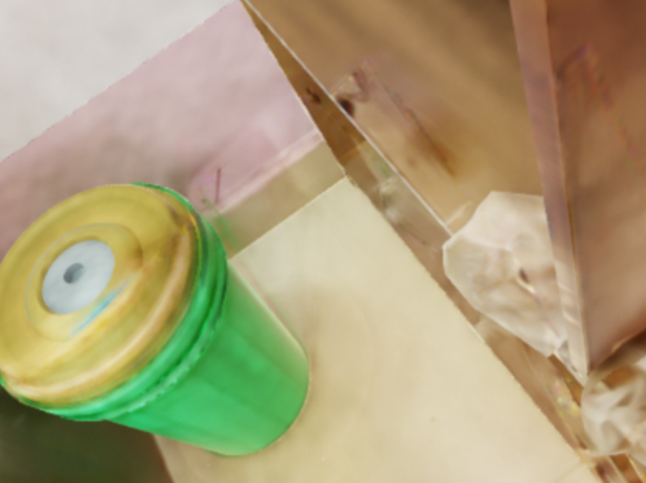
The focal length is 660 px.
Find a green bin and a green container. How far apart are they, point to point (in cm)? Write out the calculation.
Green bin: pixel (209, 372), depth ~ 72.1 cm
Green container: pixel (45, 338), depth ~ 65.9 cm
Gap in the image plane ~ 15.1 cm
Depth gap = 72.1 - 65.9 = 6.2 cm
Distance = sqrt(gap in the image plane**2 + depth gap**2) = sqrt(15.1**2 + 6.2**2) = 16.3 cm
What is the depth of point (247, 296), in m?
0.786
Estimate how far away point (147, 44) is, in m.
0.797
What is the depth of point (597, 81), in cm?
20.4
